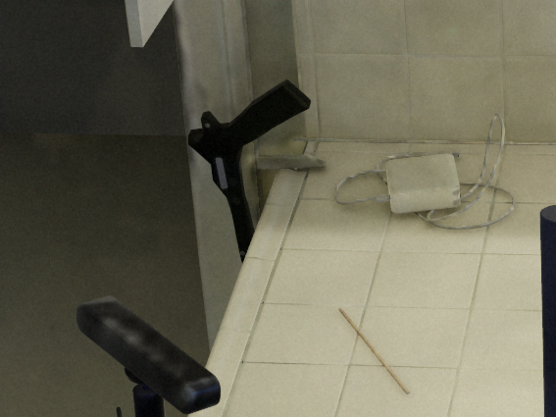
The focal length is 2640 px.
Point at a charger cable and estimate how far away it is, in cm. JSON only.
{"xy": [513, 203], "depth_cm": 294.1}
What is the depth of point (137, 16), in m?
2.291
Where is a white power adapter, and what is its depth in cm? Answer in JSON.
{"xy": [438, 172], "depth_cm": 295.4}
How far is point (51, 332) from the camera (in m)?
4.490
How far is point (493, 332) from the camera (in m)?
2.729
